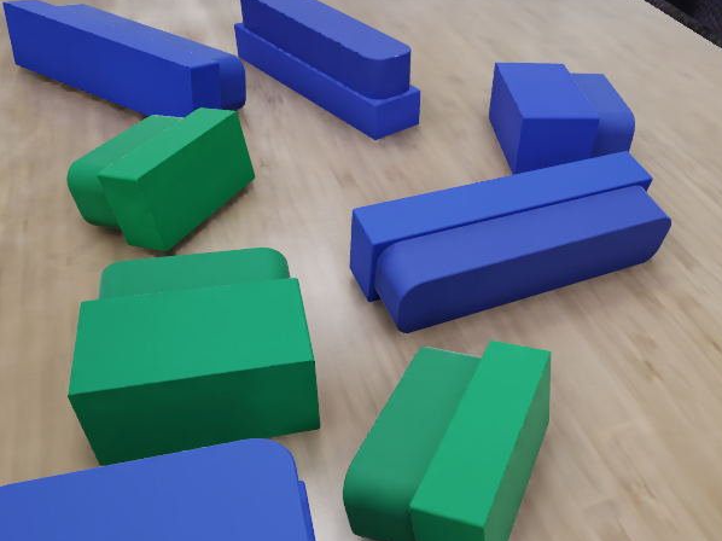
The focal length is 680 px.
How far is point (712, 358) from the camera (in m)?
0.255
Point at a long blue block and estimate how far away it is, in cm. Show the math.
Position in the image: (300, 42)
Edges: (305, 97), (354, 18)
Size in the image = sqrt((354 - 305)**2 + (97 - 18)**2) = 93 px
True size ~ 4.9 cm
Distance = focal length * true size / size in the image = 680 * 4.9 / 93 = 35.8 cm
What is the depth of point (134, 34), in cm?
34.3
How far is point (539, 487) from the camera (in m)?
0.207
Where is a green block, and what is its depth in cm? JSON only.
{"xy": [252, 377], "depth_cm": 19.1}
